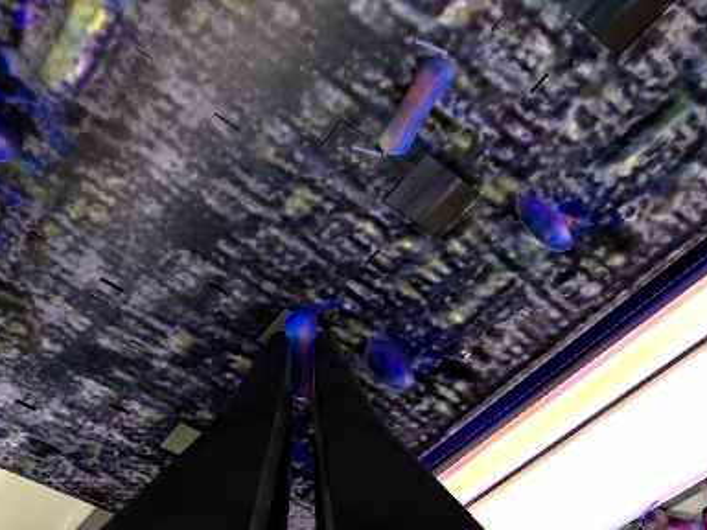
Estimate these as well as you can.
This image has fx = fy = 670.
Q: Given 22 cm, is pixel <179, 247> nearer the camera than that?
A: Yes
Q: Given 10 cm, is pixel <420, 363> nearer the camera than that?
A: No
Q: Given 20 cm, is the blue-purple resistor at <417, 100> nearer the camera than that?
A: Yes
Q: Given 30 cm, is pixel <663, 356> nearer the camera than that?
A: Yes
Q: Given 6.8 cm, is pixel <663, 247> nearer the camera than that?
A: No
Q: Given 6 cm, is pixel <225, 59> nearer the camera than that?
A: No
Q: pixel <643, 184> further than 30 cm from cam
A: No
